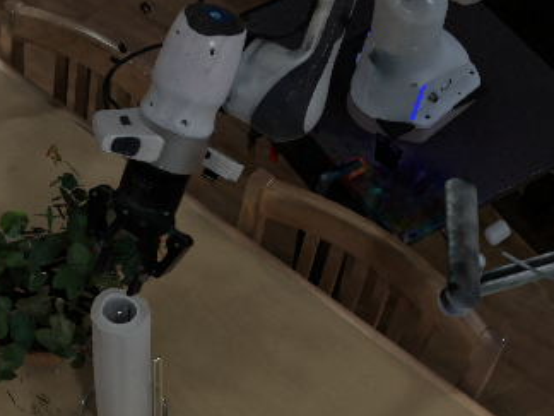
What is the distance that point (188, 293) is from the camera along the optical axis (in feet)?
6.52

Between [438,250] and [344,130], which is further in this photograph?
[438,250]

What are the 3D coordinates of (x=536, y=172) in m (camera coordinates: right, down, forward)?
(0.425, -0.059, 2.132)

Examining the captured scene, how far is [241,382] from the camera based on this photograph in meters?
1.90

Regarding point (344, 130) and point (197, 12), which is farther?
point (344, 130)

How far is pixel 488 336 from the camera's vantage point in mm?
1868

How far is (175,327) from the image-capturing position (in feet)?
6.39

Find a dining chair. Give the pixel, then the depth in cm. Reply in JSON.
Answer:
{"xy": [267, 194], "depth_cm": 200.5}

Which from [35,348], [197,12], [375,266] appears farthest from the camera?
[375,266]

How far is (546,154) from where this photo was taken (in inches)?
84.88

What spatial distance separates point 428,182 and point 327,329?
31.2 cm

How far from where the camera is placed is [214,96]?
1394 millimetres

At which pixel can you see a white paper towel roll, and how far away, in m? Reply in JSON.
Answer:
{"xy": [130, 356], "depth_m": 1.644}

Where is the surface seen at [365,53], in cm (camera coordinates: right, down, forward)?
(14.3, -25.1, 210.0)

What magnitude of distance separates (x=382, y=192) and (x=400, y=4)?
310mm

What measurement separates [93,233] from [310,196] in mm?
549

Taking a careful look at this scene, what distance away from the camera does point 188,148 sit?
141.5 cm

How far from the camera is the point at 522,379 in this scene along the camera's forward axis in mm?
2803

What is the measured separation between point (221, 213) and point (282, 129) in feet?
5.14
